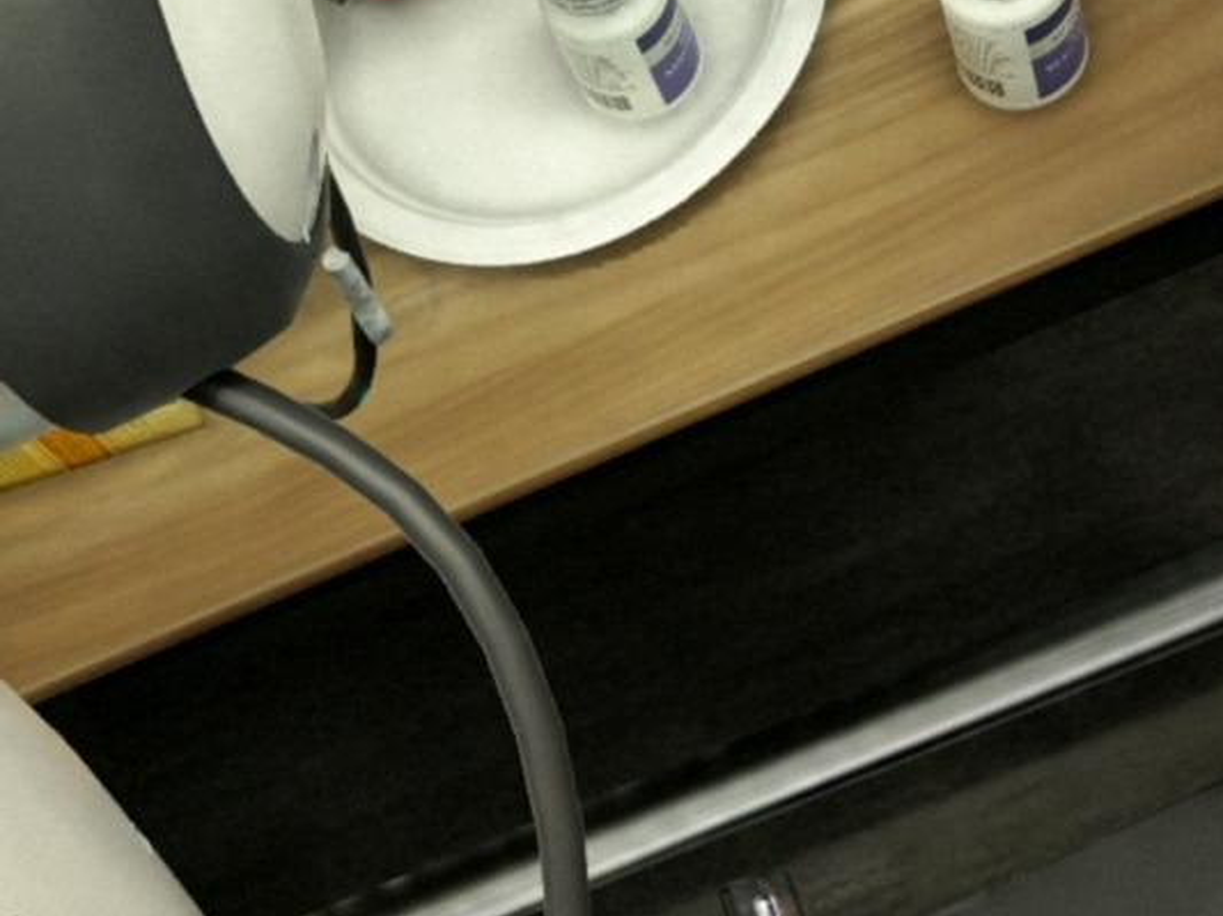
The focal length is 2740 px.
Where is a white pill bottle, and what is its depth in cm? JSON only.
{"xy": [1047, 33], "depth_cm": 92.4}
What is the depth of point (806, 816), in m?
1.999
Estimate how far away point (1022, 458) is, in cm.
206.9
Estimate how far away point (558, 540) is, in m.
2.129
